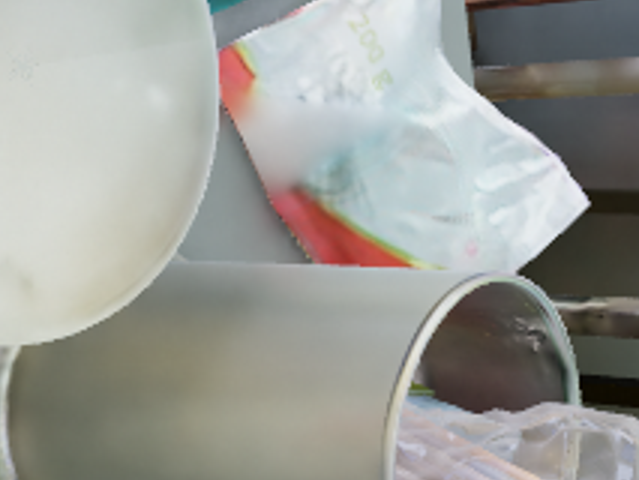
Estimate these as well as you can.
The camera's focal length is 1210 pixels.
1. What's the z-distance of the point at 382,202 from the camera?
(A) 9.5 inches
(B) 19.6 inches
B
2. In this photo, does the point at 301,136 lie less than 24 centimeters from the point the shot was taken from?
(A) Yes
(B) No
B
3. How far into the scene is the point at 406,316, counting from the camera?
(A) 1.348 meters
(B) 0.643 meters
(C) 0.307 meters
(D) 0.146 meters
C
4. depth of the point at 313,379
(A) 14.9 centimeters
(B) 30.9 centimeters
B
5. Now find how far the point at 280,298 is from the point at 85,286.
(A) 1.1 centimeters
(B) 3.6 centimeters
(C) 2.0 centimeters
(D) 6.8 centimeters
D
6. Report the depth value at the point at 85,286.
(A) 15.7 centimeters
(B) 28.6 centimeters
B
